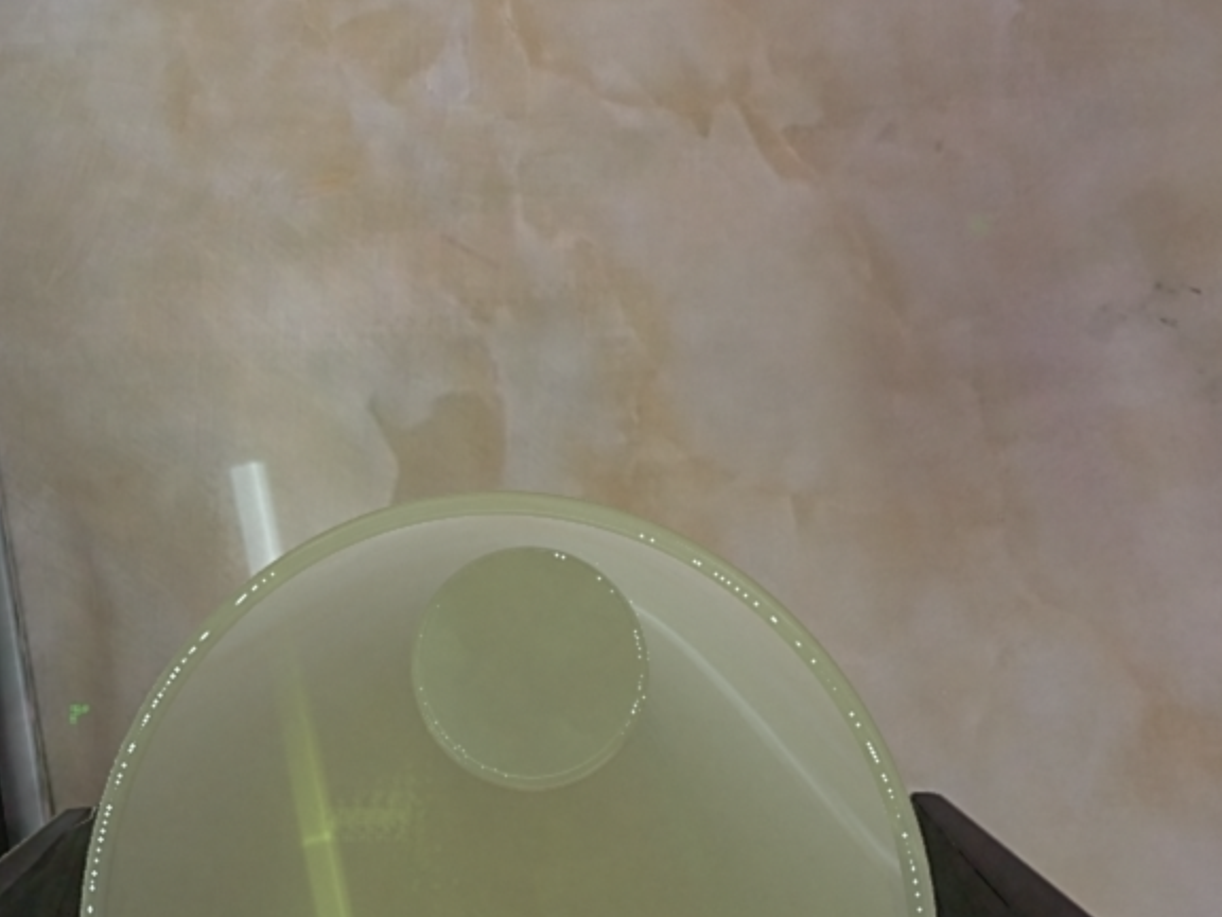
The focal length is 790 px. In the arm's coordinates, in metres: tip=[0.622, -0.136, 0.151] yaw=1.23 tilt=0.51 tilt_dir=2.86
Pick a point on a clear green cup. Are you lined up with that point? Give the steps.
Clear green cup: at (546, 769)
Where the gripper would land: (523, 679)
Offset right in the image ≈ 0.005 m
Offset up in the image ≈ -0.017 m
Image right, in the arm's axes = (cos(yaw), sin(yaw)) = (cos(1.23), sin(1.23)) = (0.334, 0.942)
Image up, in the arm's axes = (-sin(yaw), cos(yaw)) = (-0.942, 0.334)
Move = offset right * image right + offset up * image up = 0.005 * (0.334, 0.942) + (-0.017) * (-0.942, 0.334) = (0.018, -0.001) m
Goal = tip + move = (0.622, -0.136) + (0.018, -0.001) = (0.640, -0.137) m
Length of the move = sqrt(0.018^2 + (-0.001)^2) = 0.018 m
Lined up (within 0.02 m)? 0.018 < 0.02, so yes
